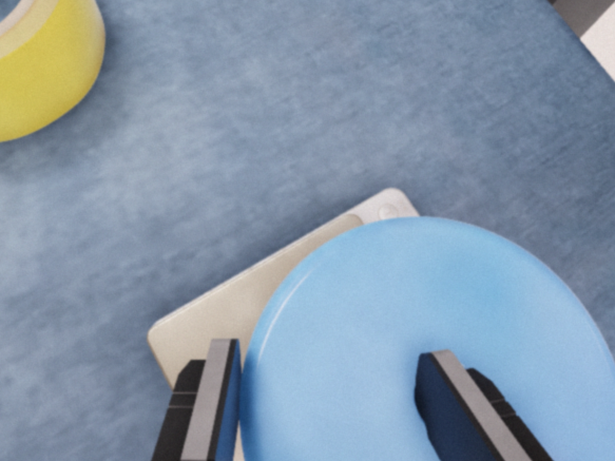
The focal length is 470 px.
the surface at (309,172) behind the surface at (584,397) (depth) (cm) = 9.4
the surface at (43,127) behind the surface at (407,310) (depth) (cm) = 8.9
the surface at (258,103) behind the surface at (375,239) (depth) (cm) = 9.3
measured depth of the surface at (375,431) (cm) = 12.1
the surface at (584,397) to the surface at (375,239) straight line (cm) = 7.0
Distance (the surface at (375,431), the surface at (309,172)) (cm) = 13.0
